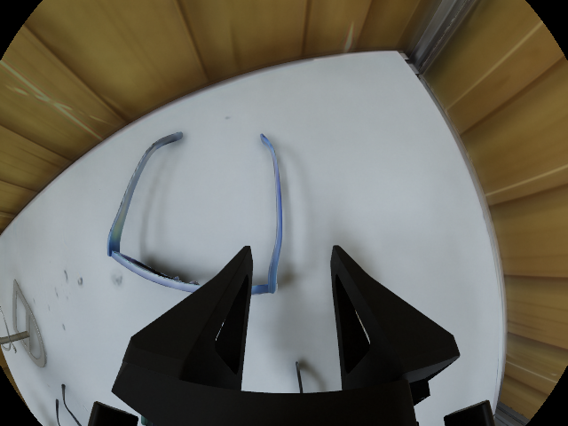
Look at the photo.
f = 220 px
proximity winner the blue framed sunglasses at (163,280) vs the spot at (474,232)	the blue framed sunglasses at (163,280)
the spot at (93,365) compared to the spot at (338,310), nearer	the spot at (338,310)
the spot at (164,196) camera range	19.4 cm
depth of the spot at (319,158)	19.7 cm
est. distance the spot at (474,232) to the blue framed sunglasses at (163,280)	30.6 cm
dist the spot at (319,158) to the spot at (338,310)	14.0 cm
